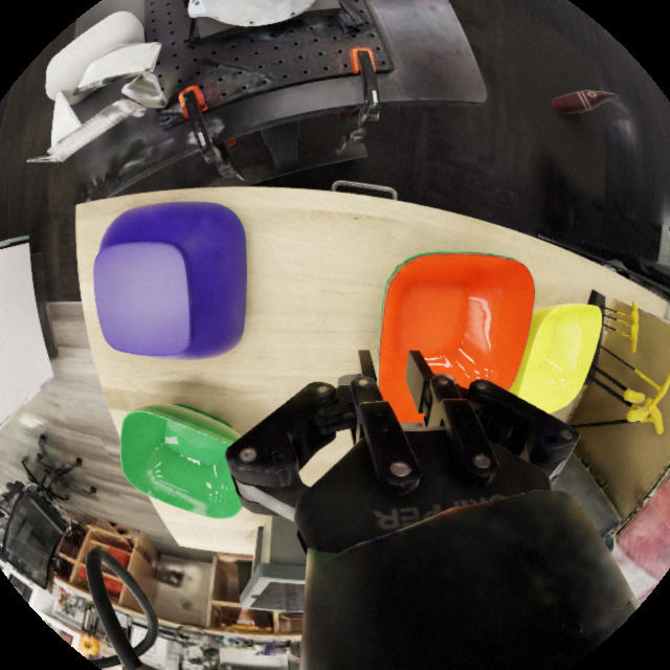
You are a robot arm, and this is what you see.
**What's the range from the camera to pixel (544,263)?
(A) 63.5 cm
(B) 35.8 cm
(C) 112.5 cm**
B

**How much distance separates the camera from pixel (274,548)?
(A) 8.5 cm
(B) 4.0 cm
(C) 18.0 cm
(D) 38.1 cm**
D

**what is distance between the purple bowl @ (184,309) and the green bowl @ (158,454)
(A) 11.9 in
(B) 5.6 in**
A

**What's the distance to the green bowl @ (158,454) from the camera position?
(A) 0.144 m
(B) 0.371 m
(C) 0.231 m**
B

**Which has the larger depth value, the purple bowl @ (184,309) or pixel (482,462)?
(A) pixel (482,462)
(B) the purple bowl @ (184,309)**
B

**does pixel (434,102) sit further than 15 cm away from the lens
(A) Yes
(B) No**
A

